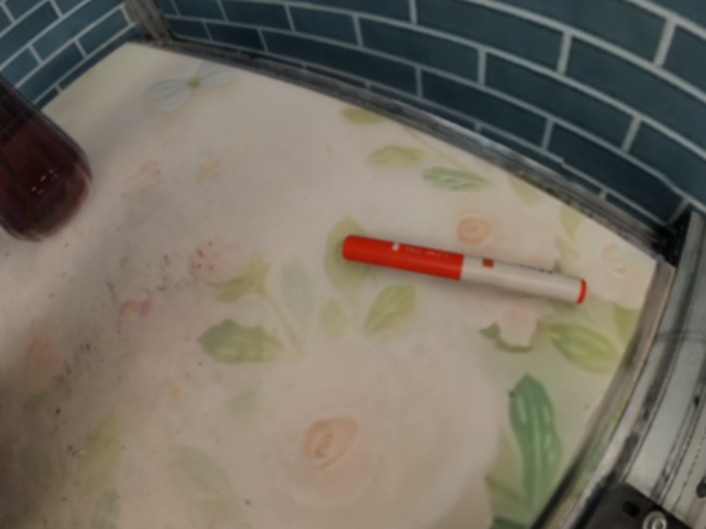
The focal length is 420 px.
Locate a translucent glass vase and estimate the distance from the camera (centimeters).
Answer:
(20, 175), 24.3 centimeters

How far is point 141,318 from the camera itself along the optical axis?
247mm

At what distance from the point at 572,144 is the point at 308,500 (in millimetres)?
310

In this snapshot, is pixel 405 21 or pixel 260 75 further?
pixel 260 75

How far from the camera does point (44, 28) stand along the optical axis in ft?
1.363

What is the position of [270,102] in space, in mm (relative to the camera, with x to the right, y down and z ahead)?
(-72, -146, 349)

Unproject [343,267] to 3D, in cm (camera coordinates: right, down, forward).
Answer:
(-0.5, 0.2, 24.9)

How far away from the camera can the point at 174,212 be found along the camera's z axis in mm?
292

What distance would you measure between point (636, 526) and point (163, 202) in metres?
0.371

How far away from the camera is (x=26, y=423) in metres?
0.214

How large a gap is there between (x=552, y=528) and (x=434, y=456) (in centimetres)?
7.4

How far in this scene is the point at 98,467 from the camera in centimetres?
19.6

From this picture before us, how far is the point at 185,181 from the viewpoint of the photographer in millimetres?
308

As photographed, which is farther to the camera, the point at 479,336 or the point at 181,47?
the point at 181,47

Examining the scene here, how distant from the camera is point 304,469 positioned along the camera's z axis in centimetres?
19.0

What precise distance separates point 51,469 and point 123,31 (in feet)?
2.061

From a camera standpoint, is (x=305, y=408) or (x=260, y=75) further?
(x=260, y=75)

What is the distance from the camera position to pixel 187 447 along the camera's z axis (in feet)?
0.656
